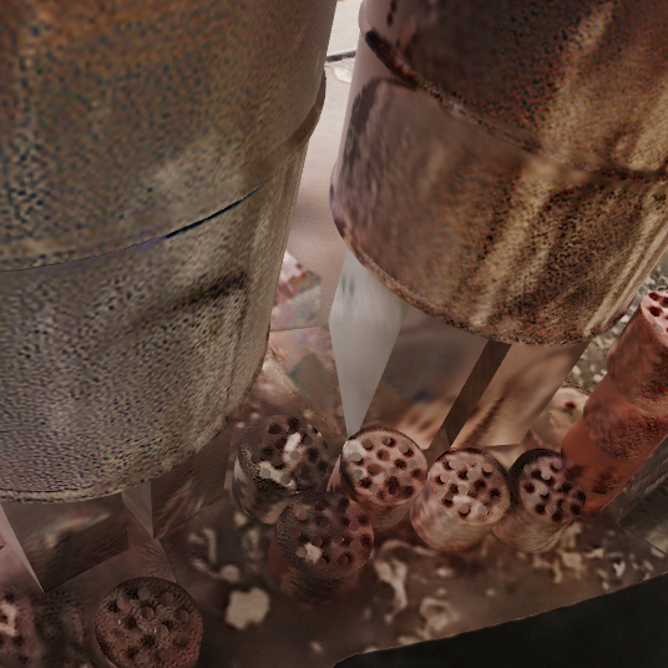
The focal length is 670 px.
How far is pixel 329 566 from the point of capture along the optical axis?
65.7 cm

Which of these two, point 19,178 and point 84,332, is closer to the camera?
point 19,178

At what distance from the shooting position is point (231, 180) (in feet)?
0.943

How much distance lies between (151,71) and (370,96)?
0.362 meters

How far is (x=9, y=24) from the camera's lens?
0.560 ft

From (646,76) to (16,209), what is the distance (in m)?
0.389

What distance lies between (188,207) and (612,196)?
1.116ft

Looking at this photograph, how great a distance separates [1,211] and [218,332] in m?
0.167

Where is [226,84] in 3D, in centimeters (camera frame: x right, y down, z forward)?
(-4.0, -9.5, 24.2)

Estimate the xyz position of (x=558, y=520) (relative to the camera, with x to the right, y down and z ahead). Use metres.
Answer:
(0.264, 0.217, 0.739)

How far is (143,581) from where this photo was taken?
0.606 m

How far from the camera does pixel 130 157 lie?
0.235m

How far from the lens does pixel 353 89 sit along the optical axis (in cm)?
58.9

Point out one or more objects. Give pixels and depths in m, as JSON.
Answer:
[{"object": "rusty brown cylinder", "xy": [487, 94], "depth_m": 0.446}, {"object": "honeycomb briquette", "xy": [279, 477], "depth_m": 0.715}]

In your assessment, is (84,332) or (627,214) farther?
(627,214)

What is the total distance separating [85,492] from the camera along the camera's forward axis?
418 mm

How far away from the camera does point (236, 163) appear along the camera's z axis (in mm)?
283

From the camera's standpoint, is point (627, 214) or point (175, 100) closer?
point (175, 100)
